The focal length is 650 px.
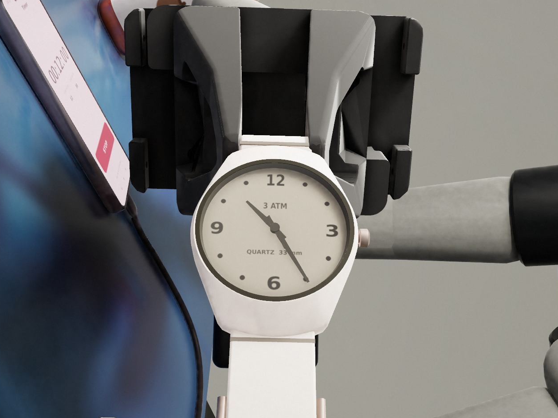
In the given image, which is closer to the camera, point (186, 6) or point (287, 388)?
point (287, 388)

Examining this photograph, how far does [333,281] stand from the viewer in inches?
4.91

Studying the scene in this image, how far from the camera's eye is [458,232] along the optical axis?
57.5 cm

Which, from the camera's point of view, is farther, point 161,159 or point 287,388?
point 161,159

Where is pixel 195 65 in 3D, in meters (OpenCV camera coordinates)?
(-0.023, -0.040, 0.181)

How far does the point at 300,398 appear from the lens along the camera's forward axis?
0.116m

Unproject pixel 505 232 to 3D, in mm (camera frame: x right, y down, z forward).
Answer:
(195, 21, 560)

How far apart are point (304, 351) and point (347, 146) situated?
0.108 m

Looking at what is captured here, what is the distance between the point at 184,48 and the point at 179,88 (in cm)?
1.9

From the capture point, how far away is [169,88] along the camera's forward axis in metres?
0.234

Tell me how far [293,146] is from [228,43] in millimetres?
52

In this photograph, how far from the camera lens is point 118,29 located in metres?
0.606

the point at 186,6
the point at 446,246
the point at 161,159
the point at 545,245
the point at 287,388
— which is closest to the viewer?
the point at 287,388

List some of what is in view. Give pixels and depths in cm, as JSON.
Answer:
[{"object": "black charging cable", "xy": [130, 205], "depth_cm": 48.4}, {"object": "white wristwatch", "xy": [254, 231], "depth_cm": 12.9}, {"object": "smartphone", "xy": [38, 58], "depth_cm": 39.6}]

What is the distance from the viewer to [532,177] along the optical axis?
0.558 metres

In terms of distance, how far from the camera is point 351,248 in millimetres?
128

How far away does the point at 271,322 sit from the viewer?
0.401ft

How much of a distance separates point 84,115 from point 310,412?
0.368 meters
